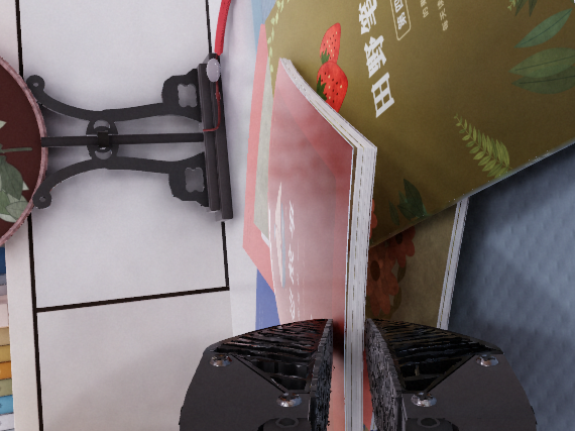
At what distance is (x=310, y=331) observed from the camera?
168mm

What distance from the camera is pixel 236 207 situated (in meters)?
0.599

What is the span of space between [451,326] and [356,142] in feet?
0.416

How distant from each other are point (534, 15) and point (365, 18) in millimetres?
103

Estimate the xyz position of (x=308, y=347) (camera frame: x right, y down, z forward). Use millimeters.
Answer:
(5, 30, 152)

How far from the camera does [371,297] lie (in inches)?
11.55

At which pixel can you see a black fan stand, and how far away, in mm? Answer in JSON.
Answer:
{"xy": [208, 165], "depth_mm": 608}

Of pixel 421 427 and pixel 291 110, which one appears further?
pixel 291 110

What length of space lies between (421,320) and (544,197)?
0.244ft

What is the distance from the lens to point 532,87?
19.3 cm

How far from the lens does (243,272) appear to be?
0.590 m

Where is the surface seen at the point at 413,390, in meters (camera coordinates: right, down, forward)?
(0.024, 0.034, 0.128)

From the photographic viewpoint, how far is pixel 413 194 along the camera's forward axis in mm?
250

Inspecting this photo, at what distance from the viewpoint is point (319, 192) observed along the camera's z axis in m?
0.207

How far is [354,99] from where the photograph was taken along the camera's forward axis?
292 mm

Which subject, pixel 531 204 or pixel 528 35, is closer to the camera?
pixel 528 35

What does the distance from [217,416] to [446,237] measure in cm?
14.2

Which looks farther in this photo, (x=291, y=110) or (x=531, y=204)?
(x=291, y=110)
